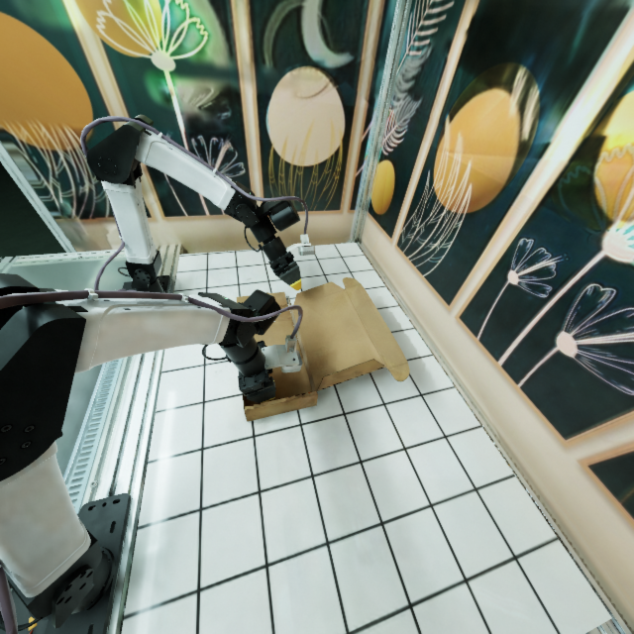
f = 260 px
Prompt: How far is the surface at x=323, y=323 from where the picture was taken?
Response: about 67.0 centimeters

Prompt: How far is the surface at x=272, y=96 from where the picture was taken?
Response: about 75.4 centimeters

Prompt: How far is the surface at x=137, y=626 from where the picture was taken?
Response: about 35.3 centimeters

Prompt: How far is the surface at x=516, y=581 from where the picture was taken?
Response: about 41.1 centimeters

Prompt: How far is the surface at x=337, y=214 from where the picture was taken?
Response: about 107.5 centimeters

